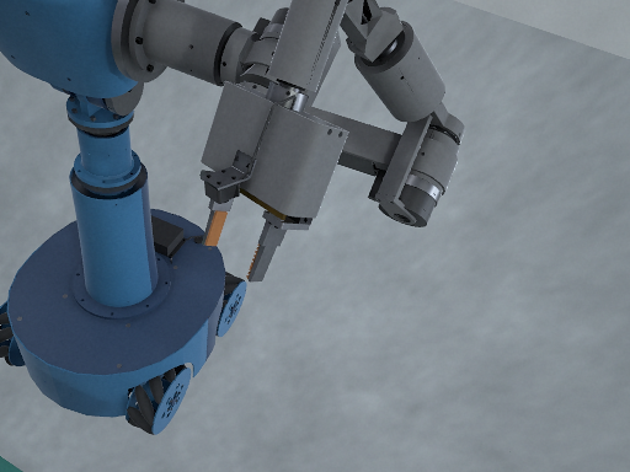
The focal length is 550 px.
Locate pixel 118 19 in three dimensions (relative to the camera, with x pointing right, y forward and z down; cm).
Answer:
(-26.2, 73.5, -29.0)

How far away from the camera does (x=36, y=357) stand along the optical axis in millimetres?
1283

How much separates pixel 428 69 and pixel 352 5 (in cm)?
11.9

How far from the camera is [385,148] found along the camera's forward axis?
0.693m

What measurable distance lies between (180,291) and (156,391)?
0.266 meters

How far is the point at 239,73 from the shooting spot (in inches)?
30.35

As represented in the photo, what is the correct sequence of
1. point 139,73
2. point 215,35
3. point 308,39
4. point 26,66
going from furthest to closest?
point 26,66
point 139,73
point 215,35
point 308,39

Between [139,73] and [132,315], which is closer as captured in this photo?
[139,73]

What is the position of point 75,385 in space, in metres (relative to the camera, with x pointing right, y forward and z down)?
(-0.572, 1.313, 0.357)

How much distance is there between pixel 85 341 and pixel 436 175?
3.359ft

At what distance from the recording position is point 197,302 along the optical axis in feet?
4.804

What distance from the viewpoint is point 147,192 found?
123.4 centimetres

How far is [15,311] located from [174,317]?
0.381m

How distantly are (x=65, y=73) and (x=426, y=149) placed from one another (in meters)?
0.584

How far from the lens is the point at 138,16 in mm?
747

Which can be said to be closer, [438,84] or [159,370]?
[438,84]

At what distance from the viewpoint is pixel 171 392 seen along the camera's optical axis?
1396 millimetres

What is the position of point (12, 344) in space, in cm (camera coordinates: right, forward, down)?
(-77.9, 141.6, 28.1)

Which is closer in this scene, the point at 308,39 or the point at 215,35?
the point at 308,39

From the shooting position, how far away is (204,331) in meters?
1.452

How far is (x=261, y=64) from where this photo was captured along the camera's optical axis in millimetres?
739

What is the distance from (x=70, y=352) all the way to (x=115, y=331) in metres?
0.110

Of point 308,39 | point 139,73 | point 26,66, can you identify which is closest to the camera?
point 308,39
